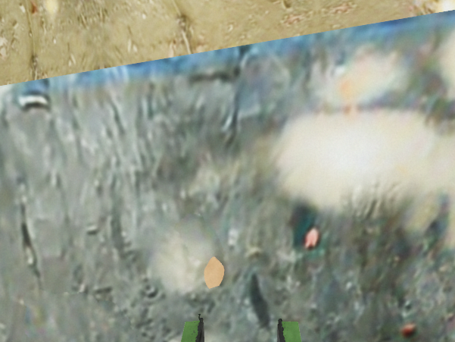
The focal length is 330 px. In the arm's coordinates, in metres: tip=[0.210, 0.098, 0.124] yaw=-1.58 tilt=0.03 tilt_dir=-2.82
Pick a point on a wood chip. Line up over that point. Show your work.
Wood chip: at (216, 276)
Spot straight below the gripper: (241, 285)
Offset right in the picture ≈ -0.015 m
Offset up in the picture ≈ 0.007 m
Picture right, in the arm's axes = (cos(yaw), sin(yaw)) = (cos(-1.58), sin(-1.58)) = (-0.009, -1.000)
Picture up, in the arm's axes = (-sin(yaw), cos(yaw)) = (1.000, -0.009)
Move = offset right · picture right + offset up · picture up = -0.015 · (-0.009, -1.000) + 0.007 · (1.000, -0.009) = (0.007, 0.015) m
Goal = tip + move = (0.210, 0.098) + (0.007, 0.015) = (0.217, 0.113) m
Distance to move = √(0.007² + 0.015²) = 0.017 m
Lined up before moving (within 0.02 m)? 0.017 < 0.02, so yes
